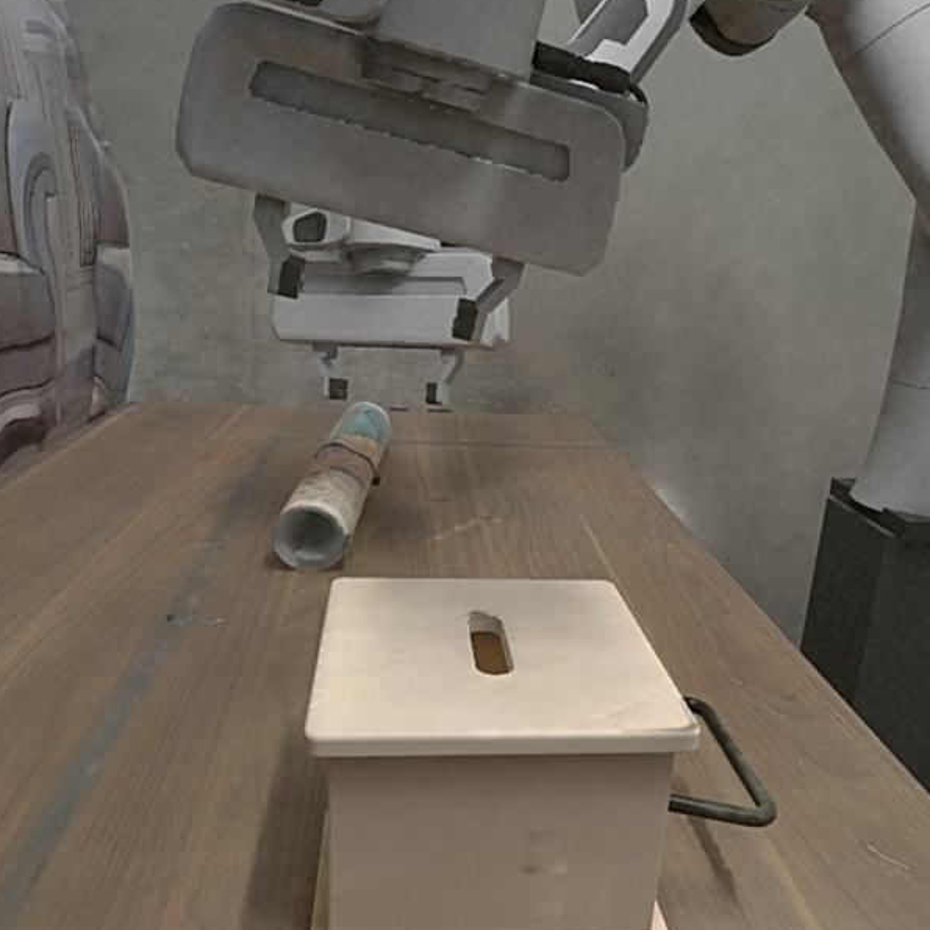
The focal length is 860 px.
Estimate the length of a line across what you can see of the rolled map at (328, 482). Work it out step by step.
Actual size ≈ 6.4 cm
Opposite edges: (308, 470), (362, 503)
Apparent size = √((362 - 308)² + (503 - 470)²) = 63 px
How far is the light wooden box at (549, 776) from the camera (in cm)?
33.2
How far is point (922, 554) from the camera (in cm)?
94.5
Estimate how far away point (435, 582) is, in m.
0.45
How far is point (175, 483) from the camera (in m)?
0.96
